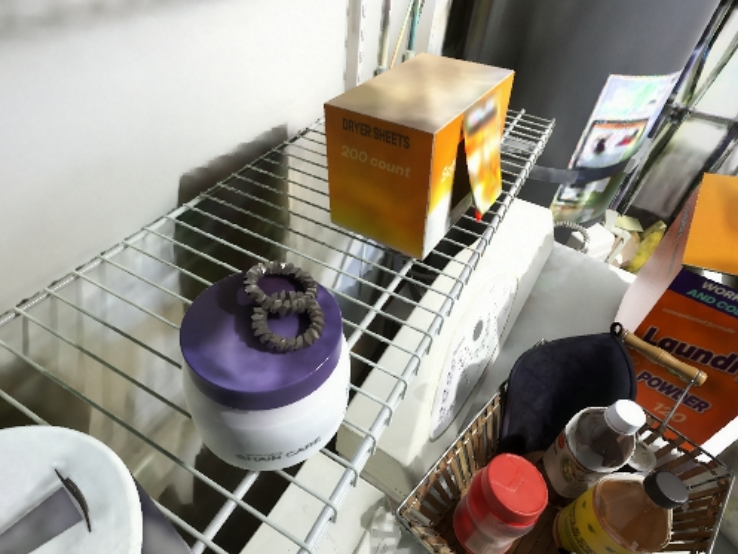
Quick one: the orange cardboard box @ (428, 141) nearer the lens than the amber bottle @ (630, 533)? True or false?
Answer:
true
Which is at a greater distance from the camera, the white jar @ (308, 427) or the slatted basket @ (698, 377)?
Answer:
The slatted basket is the farther one.
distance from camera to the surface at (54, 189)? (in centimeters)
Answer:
It's roughly 37.0 centimeters from the lens.
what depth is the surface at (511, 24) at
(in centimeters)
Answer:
The surface at (511, 24) sits about 93.1 centimeters away.
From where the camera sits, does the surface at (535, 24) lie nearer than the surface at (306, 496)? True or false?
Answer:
false
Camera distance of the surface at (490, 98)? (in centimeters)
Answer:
That's 40.7 centimeters.
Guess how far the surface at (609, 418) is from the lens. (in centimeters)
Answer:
Around 44.8 centimeters.
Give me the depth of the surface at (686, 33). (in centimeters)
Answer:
It's 84.7 centimeters away.
